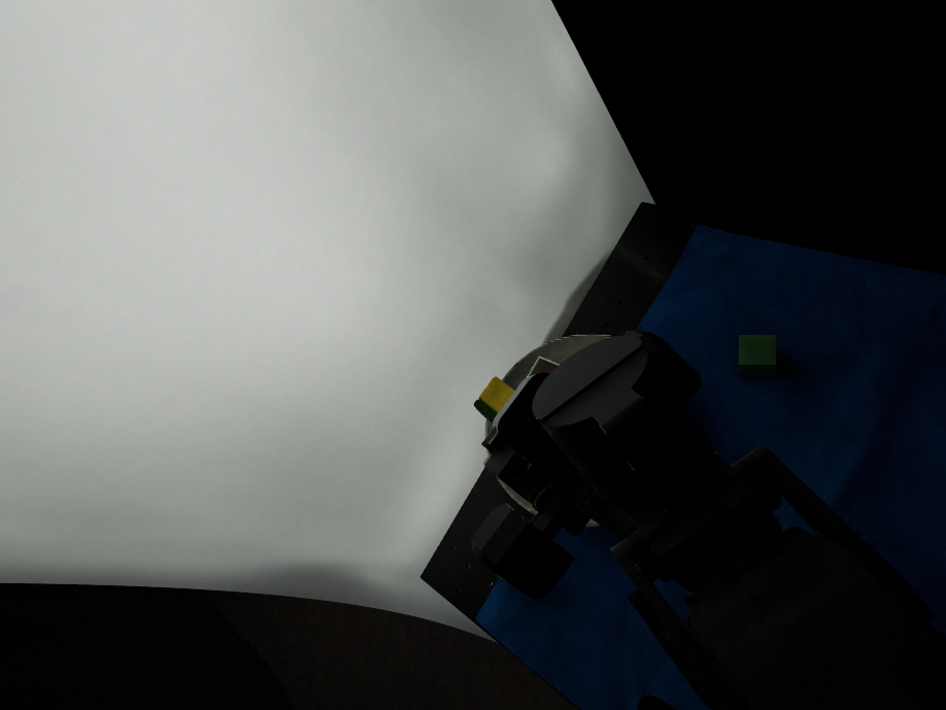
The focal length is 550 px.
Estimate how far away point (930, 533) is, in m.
0.414
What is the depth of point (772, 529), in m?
0.246
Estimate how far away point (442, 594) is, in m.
0.566
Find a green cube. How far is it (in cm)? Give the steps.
Pixel: (763, 350)
Endpoints: (757, 334), (757, 377)
Size in the image = 377 − 334 = 43 px
True size ≈ 4.0 cm
Depth = focal length × true size / size in the image = 550 × 4.0 / 43 = 51.2 cm
